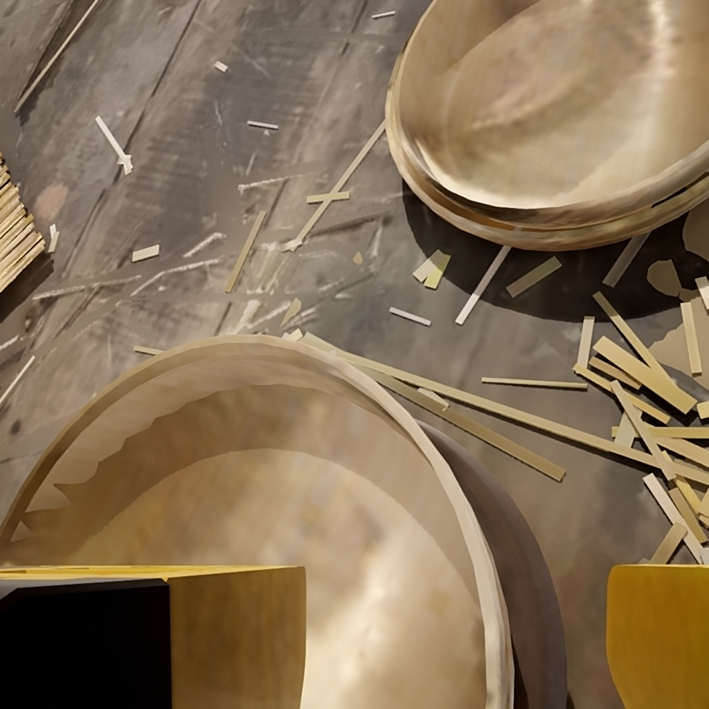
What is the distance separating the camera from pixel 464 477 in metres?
0.192

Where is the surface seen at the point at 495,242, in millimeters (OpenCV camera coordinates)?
(60, -48, 290)

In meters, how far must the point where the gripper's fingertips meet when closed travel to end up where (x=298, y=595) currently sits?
0.022

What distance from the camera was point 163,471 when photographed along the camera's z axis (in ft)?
0.731

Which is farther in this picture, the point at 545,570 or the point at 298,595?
the point at 545,570

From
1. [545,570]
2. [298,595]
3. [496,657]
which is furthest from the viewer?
[545,570]

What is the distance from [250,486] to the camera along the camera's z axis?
0.206 meters

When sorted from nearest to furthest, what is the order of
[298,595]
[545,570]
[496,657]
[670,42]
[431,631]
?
[298,595] < [496,657] < [431,631] < [545,570] < [670,42]

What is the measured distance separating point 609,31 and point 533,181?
0.246 ft

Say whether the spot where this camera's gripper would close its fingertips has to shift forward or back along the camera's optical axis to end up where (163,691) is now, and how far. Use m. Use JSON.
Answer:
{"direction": "back", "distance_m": 0.059}

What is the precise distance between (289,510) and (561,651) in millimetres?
84

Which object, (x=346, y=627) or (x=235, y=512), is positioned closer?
(x=346, y=627)

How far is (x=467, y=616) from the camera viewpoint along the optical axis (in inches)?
6.49

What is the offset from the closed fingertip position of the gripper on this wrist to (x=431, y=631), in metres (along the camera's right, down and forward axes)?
(0.006, 0.034, 0.077)

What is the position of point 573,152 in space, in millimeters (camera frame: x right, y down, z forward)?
(92, -85, 285)

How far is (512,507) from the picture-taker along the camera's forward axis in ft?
0.654

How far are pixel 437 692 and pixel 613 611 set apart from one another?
8.8 cm

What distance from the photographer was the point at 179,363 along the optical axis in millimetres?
202

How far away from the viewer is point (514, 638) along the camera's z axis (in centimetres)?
17.0

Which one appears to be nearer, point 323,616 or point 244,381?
point 323,616

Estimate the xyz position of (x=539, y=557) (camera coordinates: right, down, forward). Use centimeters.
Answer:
(5.3, 5.8, 19.4)

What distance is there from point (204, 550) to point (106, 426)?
5.0 centimetres

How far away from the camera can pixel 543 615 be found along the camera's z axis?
0.178 metres

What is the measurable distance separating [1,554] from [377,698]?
12.3 cm

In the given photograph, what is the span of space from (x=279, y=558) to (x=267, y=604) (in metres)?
0.138

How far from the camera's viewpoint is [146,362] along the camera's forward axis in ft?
0.665

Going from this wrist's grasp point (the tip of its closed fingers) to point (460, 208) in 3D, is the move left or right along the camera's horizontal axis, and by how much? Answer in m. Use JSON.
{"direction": "right", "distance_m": 0.035}
